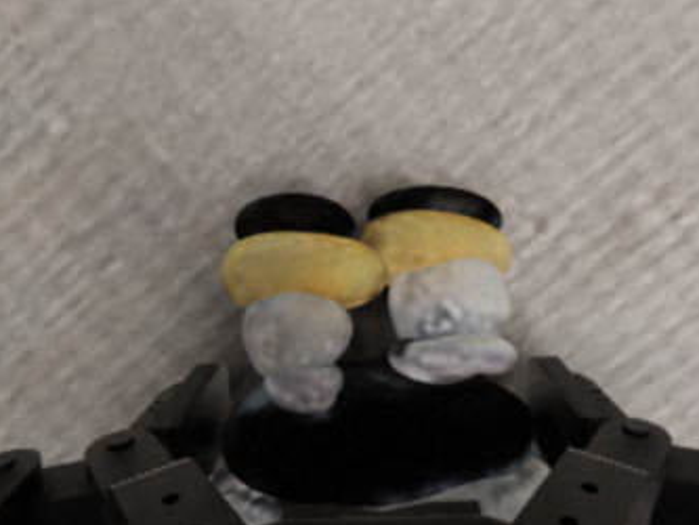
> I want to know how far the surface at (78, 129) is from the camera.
15.7 centimetres.
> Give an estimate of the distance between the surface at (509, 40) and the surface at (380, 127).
4.4 centimetres.
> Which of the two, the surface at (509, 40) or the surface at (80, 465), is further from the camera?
The surface at (509, 40).
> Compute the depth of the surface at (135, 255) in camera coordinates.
16.5 centimetres.
